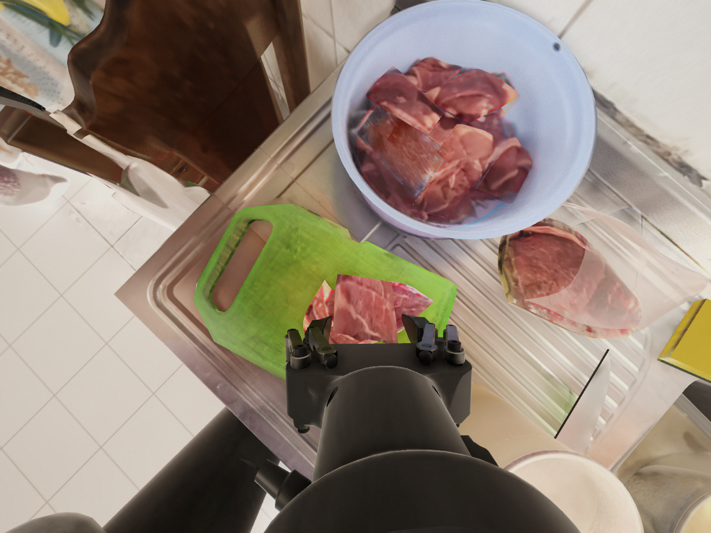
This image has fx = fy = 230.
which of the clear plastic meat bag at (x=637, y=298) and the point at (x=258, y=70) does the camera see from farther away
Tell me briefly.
The point at (x=258, y=70) is further away.
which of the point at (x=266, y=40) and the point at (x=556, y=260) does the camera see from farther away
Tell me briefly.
The point at (x=266, y=40) is further away.
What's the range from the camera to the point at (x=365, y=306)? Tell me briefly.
265 millimeters or so.
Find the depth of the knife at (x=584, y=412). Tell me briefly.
Depth: 274 millimeters.
